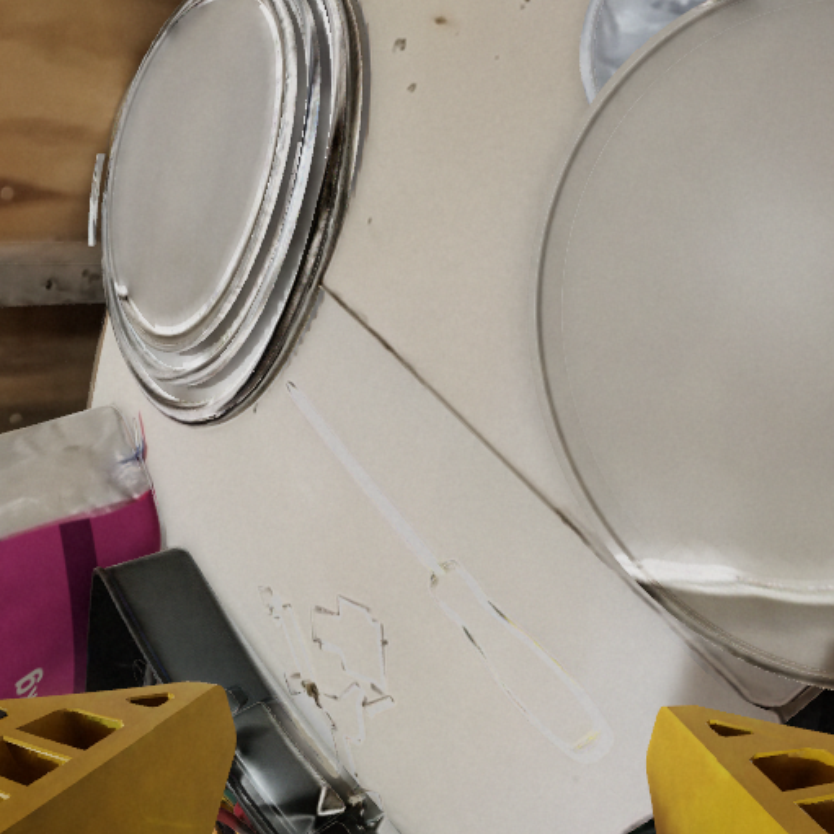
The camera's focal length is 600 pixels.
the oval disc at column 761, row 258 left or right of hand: right
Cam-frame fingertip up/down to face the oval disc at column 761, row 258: up
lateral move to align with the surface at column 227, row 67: left: 16.2 centimetres
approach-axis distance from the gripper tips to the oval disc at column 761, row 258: 12.8 centimetres
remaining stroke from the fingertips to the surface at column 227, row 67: 32.0 centimetres
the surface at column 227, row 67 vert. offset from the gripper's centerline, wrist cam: up: 20.6 centimetres
